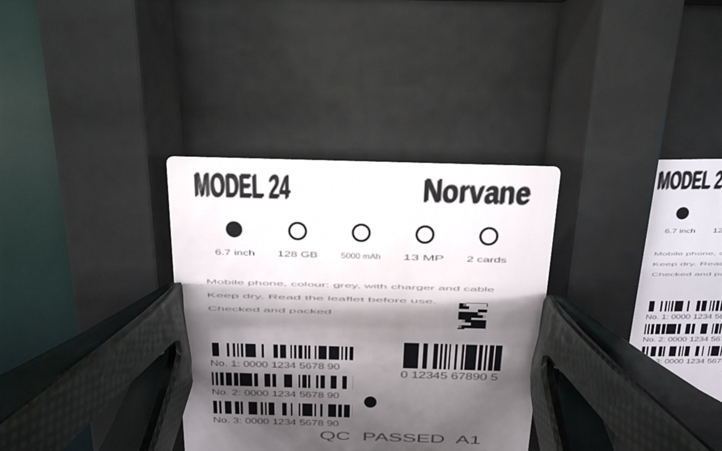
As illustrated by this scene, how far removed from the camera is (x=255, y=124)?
0.125 metres

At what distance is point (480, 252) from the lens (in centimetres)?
9.6

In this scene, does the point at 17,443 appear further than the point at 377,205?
No

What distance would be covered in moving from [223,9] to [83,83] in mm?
39

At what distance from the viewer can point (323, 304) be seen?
0.324 ft

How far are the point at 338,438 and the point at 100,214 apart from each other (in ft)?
0.247

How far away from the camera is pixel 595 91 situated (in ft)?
0.330

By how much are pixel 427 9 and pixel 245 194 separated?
67 mm

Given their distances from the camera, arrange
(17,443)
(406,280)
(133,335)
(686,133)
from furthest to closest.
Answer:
(686,133)
(406,280)
(133,335)
(17,443)

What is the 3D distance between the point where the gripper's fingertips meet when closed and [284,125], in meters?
0.056

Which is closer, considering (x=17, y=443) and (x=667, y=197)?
(x=17, y=443)

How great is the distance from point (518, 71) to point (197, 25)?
0.274ft

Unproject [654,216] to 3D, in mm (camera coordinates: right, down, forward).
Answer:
(79, -2, 126)

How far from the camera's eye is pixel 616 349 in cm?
7.5

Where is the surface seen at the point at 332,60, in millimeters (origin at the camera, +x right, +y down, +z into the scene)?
(-7, -43, 121)

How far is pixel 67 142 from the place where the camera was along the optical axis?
0.105 meters

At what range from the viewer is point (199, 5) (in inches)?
4.66

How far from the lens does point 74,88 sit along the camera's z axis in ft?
0.336

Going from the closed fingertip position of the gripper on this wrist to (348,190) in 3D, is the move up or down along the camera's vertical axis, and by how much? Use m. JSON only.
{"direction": "up", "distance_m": 0.026}

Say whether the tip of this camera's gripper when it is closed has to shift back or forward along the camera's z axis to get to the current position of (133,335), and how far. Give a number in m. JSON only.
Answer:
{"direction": "back", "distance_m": 0.023}

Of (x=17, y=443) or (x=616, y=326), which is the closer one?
(x=17, y=443)

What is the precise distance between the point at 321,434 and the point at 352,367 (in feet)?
0.059

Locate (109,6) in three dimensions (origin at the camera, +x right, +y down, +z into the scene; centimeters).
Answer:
(-5.3, -4.6, 9.9)

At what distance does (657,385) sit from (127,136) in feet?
0.361

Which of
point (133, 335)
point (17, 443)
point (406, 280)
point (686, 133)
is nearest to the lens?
point (17, 443)

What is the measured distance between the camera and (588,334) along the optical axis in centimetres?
8.0

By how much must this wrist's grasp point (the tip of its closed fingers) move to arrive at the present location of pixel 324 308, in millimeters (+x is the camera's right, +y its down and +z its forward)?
(-7, -2, -1)
